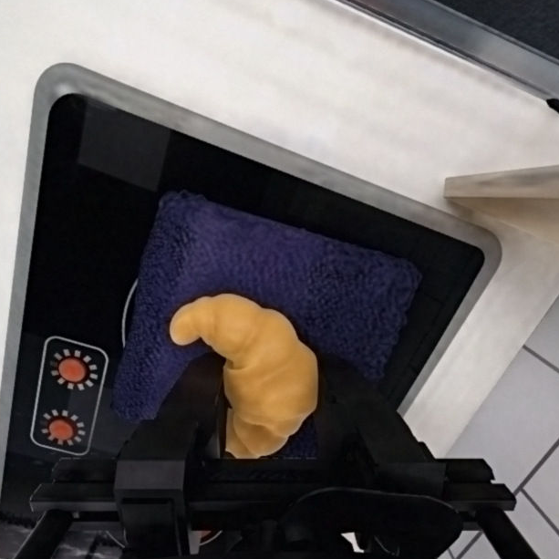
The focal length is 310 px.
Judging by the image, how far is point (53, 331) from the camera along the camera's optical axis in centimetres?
13.0

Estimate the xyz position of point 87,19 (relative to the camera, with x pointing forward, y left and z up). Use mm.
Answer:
(108, 66, 88)

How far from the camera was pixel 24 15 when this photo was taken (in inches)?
4.19

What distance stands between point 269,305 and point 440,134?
0.302 feet

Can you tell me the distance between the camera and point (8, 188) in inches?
4.68

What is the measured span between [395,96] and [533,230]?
0.243 feet

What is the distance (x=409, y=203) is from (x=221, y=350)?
0.09 m

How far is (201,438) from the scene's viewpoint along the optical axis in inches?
2.58

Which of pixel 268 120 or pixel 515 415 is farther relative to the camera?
pixel 515 415

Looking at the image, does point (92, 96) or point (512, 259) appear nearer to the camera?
point (92, 96)

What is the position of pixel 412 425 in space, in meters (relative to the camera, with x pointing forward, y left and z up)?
(0.159, -0.069, -0.078)

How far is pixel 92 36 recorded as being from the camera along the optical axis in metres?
0.11

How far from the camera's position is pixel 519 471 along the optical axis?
12.9cm

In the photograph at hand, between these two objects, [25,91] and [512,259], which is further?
[512,259]

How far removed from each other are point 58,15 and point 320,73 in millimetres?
91

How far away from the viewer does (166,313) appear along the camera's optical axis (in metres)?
0.11

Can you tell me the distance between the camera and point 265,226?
11.0 centimetres
